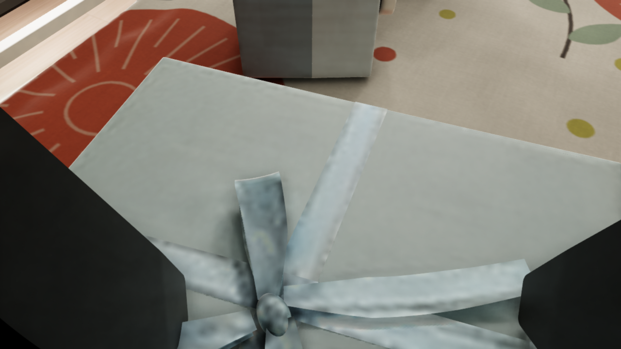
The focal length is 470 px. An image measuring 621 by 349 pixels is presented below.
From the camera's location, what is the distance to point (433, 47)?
0.954 ft

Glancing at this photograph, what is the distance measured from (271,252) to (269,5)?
158 millimetres

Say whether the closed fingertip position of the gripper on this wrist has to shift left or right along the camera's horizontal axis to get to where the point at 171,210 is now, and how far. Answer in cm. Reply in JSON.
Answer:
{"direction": "left", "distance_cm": 4.7}

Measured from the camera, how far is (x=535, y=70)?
0.909ft

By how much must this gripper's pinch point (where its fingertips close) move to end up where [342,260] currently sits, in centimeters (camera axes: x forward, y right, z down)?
(1.3, -0.2, -0.6)

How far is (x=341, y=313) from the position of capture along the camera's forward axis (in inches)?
4.15

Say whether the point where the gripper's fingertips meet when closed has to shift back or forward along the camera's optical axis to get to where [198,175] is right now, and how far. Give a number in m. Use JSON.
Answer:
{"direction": "forward", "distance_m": 0.030}

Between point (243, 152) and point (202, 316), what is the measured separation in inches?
1.96

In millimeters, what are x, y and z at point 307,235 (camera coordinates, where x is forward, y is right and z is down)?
(121, -1, 16)

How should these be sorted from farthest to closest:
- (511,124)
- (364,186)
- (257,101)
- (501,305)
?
1. (511,124)
2. (257,101)
3. (364,186)
4. (501,305)

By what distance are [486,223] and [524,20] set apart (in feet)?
0.78

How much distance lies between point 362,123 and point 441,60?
15.9 cm

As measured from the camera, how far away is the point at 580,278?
8.1cm

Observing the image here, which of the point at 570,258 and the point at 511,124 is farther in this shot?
the point at 511,124

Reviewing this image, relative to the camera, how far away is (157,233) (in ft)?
0.40

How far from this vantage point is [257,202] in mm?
115

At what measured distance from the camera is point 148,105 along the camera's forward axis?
15.1cm

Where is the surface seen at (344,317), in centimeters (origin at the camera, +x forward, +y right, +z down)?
(10.7, 0.8, 3.2)

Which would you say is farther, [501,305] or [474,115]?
[474,115]

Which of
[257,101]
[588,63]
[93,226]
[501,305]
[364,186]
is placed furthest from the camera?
[588,63]

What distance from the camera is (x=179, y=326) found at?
98 millimetres

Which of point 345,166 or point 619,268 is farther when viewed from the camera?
point 345,166

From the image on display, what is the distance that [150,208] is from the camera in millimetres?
126

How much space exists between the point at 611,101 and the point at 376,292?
22.4 cm

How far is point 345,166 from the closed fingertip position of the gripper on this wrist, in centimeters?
4.3

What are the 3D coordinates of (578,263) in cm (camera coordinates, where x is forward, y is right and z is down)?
(8.2, 4.6, 1.5)

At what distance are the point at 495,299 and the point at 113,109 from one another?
21.8 cm
